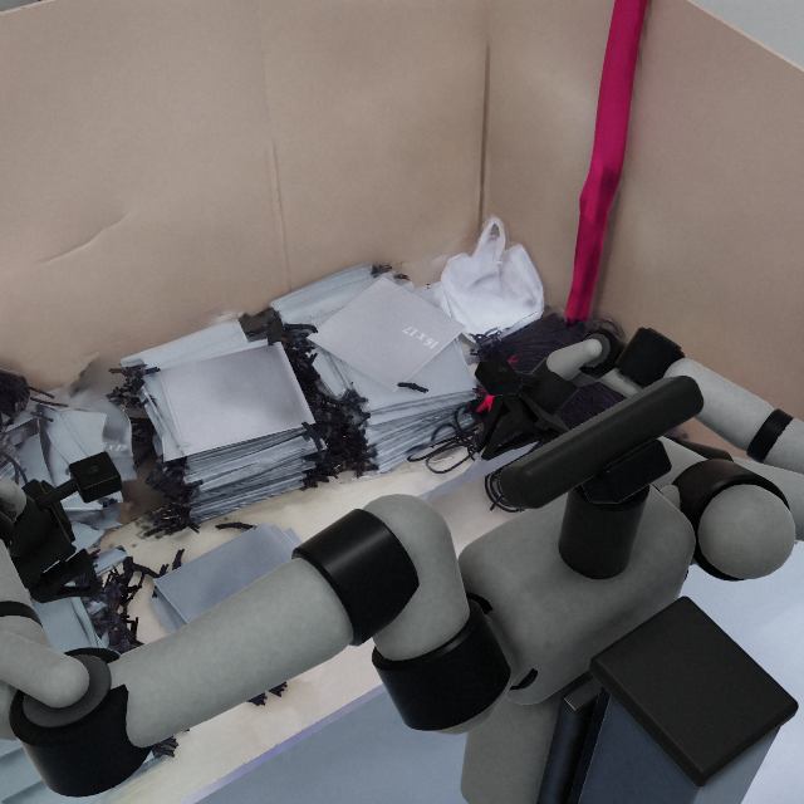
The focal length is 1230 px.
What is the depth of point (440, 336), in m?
1.759
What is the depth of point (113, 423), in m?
1.609
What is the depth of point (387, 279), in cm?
183.4
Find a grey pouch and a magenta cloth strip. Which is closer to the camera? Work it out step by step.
Grey pouch: pixel (403, 342), depth: about 174.8 cm
Magenta cloth strip: pixel (611, 140), depth: about 155.8 cm
Depths: 155.8 < 174.8
Closer to the camera: magenta cloth strip
